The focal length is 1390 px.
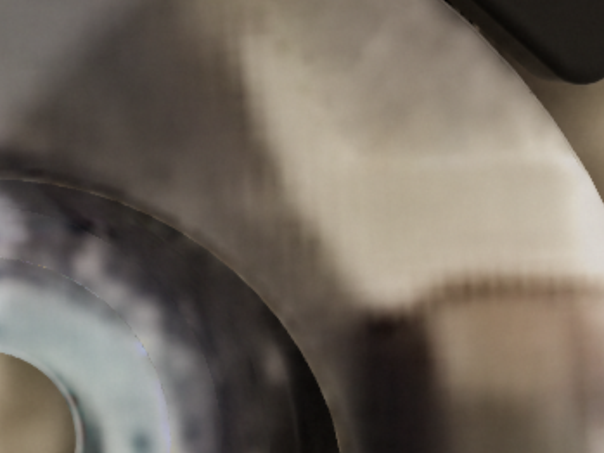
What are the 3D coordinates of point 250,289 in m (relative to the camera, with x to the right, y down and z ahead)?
(-0.004, 0.005, 0.113)

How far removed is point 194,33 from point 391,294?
25mm

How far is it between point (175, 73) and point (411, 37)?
0.018 metres

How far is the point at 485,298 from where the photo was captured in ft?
0.356

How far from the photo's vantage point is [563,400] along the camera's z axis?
4.34 inches

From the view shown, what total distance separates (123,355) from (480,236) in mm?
33

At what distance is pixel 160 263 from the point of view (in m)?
0.117

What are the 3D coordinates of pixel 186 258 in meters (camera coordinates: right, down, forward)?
(-0.009, 0.003, 0.113)

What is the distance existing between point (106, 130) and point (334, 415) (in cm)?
2.9

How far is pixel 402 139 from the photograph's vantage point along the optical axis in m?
0.106

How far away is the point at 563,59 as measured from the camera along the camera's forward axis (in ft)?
0.353

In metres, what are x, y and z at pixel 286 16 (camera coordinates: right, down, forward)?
(-0.001, -0.016, 0.104)

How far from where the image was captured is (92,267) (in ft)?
0.392

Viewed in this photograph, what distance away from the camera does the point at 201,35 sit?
0.340 ft

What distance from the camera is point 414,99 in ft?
0.347

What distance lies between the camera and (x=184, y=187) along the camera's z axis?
0.105 metres
